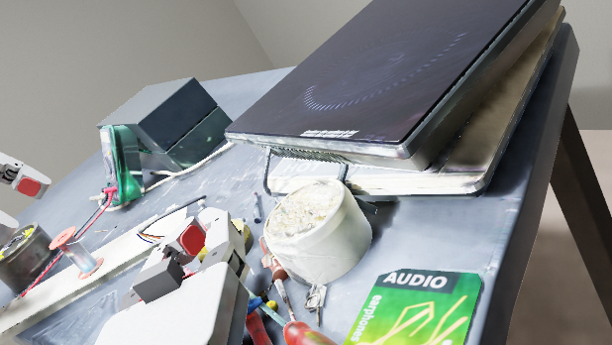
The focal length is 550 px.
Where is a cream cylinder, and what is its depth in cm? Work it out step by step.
Pixel: (322, 211)
Opposite edges: (277, 260), (358, 206)
Span in pixels = sqrt((358 - 277)**2 + (260 - 206)**2) = 97 px
Real span ~ 9.8 cm
Depth = focal length * real span / span in pixels = 550 * 9.8 / 97 = 55.6 cm
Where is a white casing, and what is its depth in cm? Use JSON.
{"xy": [133, 247], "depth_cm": 80.9}
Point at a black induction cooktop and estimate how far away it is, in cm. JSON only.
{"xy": [354, 104], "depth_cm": 55.3}
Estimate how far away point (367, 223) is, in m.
0.57
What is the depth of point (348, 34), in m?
0.76
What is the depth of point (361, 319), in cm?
47.9
